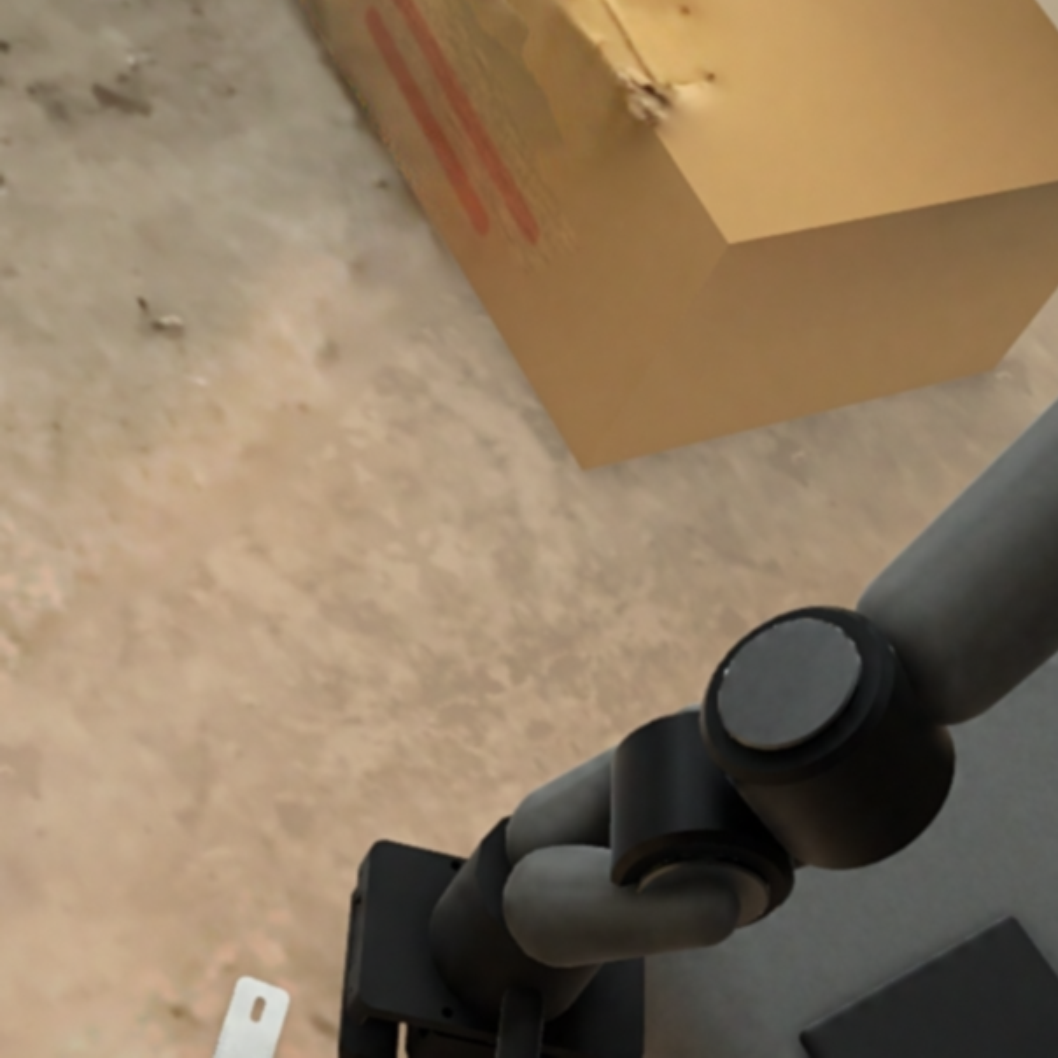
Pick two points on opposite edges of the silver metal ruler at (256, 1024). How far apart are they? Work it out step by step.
True span ≈ 2.9 cm
Edge pixels: (226, 1015), (280, 1032)
Span in the image = √((280 − 226)² + (1032 − 1015)²) = 57 px
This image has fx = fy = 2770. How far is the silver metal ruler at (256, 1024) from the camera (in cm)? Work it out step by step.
Distance = focal length × true span ÷ span in the image = 2770 × 2.9 ÷ 57 = 140.9 cm
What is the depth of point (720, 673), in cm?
84.9
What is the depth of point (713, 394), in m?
1.724
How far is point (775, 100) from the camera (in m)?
1.662
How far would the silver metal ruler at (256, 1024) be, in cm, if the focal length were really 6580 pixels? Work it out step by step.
Distance = focal length × true span ÷ span in the image = 6580 × 2.9 ÷ 57 = 334.8 cm
